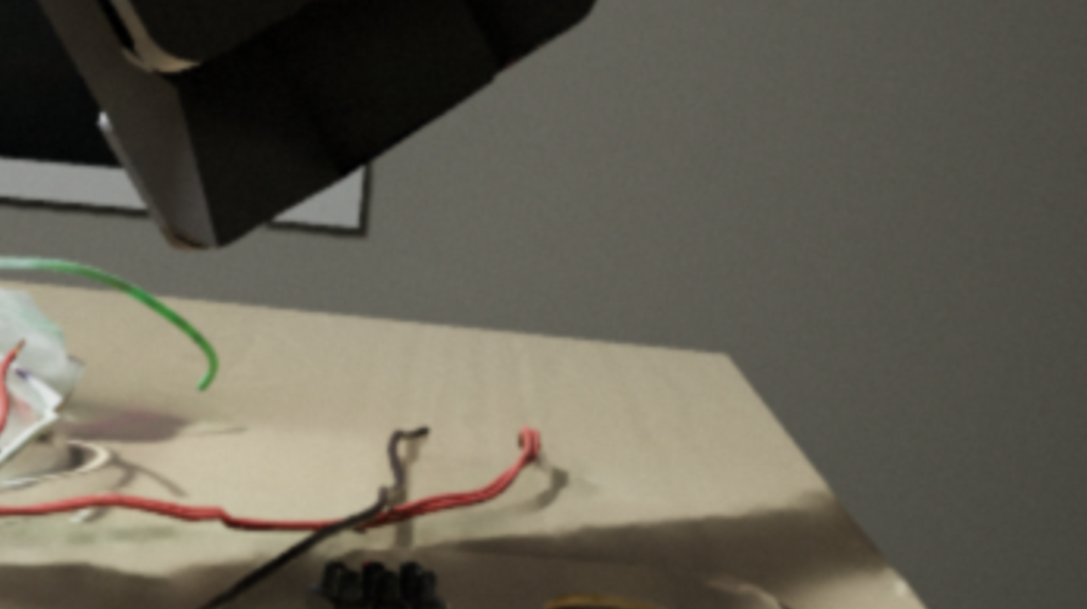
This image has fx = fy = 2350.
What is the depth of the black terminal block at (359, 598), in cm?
60.0
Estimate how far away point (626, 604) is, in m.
0.66
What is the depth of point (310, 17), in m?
0.29
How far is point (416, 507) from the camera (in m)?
0.74
